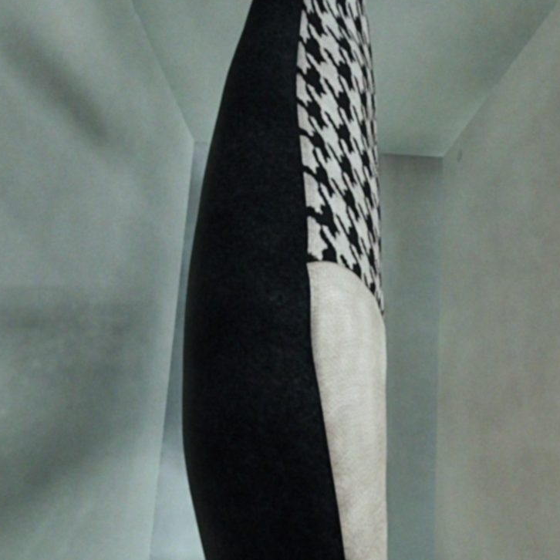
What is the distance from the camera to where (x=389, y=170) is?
2.186ft

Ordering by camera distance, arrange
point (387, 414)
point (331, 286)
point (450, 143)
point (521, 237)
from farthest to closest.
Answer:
point (450, 143), point (387, 414), point (521, 237), point (331, 286)

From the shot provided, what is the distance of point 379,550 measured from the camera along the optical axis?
0.421 feet

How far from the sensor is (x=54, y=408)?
1.035ft

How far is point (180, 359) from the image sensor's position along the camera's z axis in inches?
24.08

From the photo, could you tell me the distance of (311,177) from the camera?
16.7 centimetres

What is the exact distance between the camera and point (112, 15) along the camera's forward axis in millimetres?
393

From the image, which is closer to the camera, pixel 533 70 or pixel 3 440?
pixel 3 440

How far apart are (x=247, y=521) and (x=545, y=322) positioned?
0.35 m

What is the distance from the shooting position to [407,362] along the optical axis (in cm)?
59.9

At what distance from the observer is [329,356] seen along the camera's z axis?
148 mm

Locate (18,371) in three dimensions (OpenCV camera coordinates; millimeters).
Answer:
(-182, 65, 274)

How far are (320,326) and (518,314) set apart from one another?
0.34 meters

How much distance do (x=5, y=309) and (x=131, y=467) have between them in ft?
0.99

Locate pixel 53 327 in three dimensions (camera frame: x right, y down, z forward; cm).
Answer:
(-17.9, 3.9, 31.2)

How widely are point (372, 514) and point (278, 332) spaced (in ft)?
0.24

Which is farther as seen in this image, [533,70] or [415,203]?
[415,203]

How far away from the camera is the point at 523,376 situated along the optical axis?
0.37 metres

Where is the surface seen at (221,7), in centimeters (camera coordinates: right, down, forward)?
(-5.9, -27.8, 42.9)

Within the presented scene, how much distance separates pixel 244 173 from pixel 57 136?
0.741 feet

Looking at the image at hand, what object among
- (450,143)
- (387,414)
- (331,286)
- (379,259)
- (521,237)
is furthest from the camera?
(450,143)

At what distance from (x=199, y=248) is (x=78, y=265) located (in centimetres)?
22.0

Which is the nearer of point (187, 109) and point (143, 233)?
point (143, 233)
